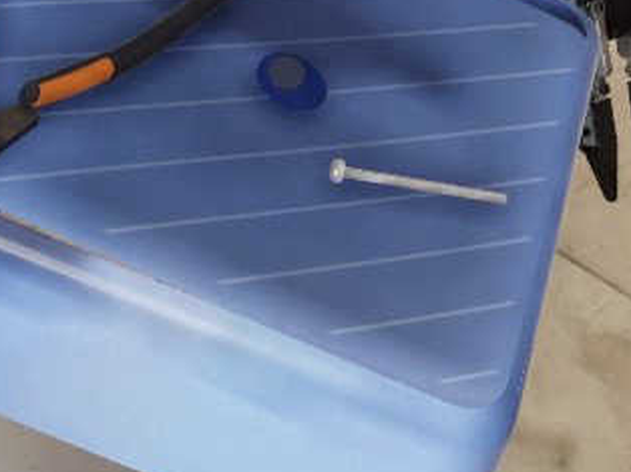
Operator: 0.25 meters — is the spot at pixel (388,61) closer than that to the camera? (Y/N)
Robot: N
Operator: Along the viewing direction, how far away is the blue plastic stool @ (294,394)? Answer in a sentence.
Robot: Judging by eye, the blue plastic stool @ (294,394) is 0.527 meters from the camera.
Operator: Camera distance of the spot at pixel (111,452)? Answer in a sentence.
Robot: The camera is separated from the spot at pixel (111,452) by 0.564 meters.
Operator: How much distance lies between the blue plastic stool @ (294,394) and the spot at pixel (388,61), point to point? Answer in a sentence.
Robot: The real-world distance between the blue plastic stool @ (294,394) and the spot at pixel (388,61) is approximately 0.146 meters.
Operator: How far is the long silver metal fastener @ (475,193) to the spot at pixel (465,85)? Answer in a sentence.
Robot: The real-world distance between the long silver metal fastener @ (475,193) and the spot at pixel (465,85) is approximately 0.061 meters.
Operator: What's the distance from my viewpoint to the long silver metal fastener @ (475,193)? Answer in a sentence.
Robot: The distance between the camera and the long silver metal fastener @ (475,193) comes out to 0.571 meters.
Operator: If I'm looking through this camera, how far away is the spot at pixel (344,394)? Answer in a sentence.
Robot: From the lens, the spot at pixel (344,394) is about 0.523 meters away.
